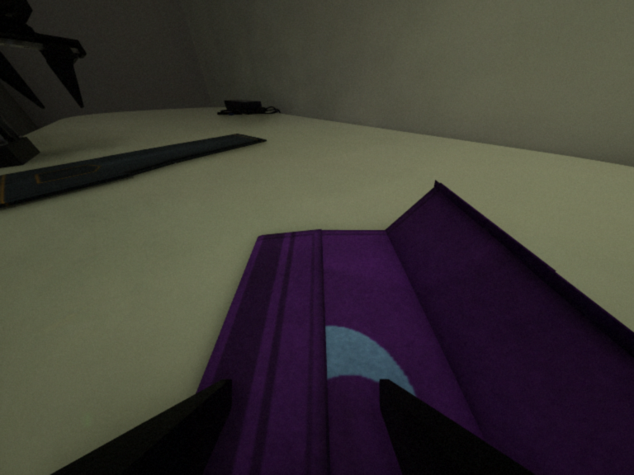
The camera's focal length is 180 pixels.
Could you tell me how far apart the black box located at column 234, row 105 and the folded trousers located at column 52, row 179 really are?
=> Approx. 43.3 inches
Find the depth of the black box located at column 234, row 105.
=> Approx. 44.0 inches
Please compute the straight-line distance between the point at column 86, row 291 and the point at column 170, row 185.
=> Approx. 8.1 inches
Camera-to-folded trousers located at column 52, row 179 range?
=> Approx. 11.3 inches
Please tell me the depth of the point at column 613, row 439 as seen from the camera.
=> Approx. 2.0 inches
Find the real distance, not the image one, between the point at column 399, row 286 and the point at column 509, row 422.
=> Approx. 2.7 inches
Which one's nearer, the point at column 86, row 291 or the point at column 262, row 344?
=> The point at column 262, row 344
